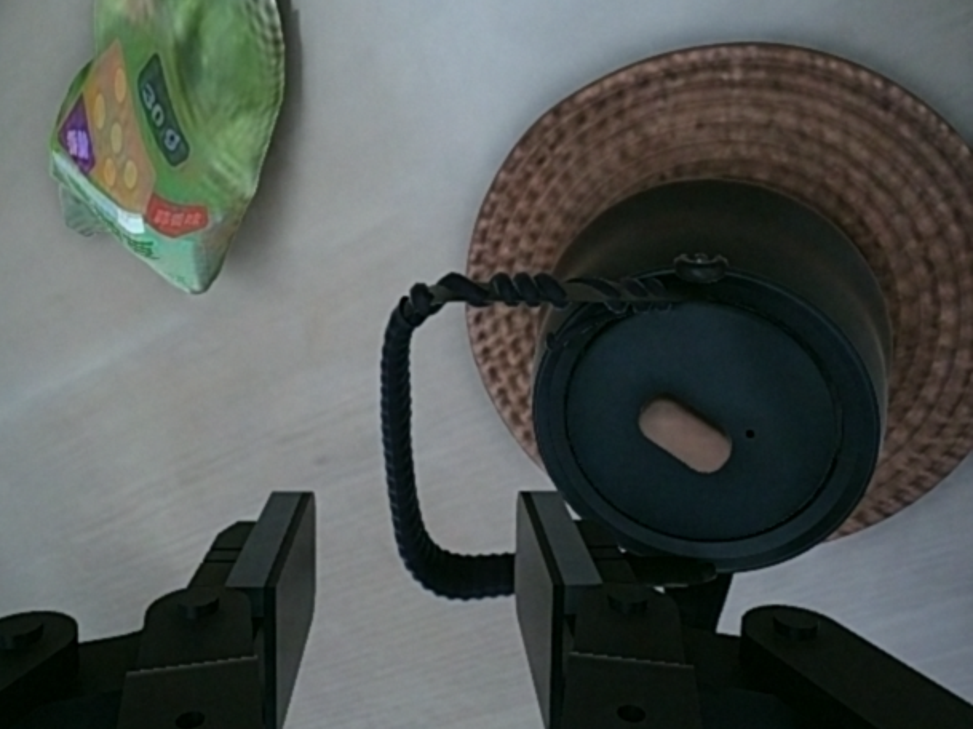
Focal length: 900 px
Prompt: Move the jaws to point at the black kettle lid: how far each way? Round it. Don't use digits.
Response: Right by six centimetres, then up by zero centimetres

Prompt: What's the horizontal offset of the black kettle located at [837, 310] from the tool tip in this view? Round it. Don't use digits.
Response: Right by nine centimetres

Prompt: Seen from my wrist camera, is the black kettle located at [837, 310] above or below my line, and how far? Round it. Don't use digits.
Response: Up by three centimetres

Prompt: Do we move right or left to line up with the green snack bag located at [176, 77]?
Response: Left

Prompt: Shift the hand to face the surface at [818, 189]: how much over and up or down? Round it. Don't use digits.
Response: Right by eleven centimetres, then up by six centimetres

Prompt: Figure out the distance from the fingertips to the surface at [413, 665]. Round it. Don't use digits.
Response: Twenty-three centimetres

